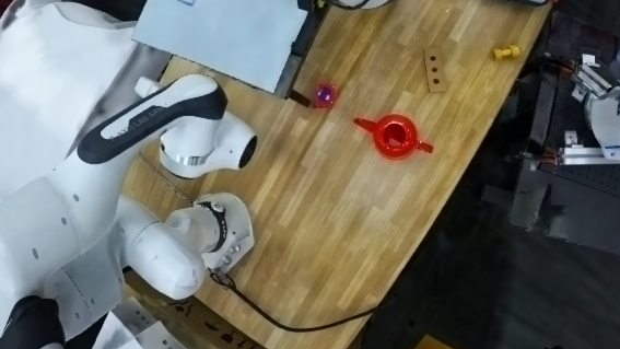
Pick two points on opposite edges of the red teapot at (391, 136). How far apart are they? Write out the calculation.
Real size ≈ 10.2 cm
Opposite edges: (376, 149), (410, 120)
Size in the image = sqrt((410 - 376)^2 + (149 - 120)^2) = 45 px
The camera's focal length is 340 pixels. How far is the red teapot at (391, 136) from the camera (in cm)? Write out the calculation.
Depth = focal length * real size / size in the image = 340 * 10.2 / 45 = 77.1 cm
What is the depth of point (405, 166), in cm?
82.3
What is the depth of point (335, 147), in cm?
84.6
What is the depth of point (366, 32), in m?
0.811
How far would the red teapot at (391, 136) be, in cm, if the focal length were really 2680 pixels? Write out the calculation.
Depth = focal length * real size / size in the image = 2680 * 10.2 / 45 = 607.5 cm
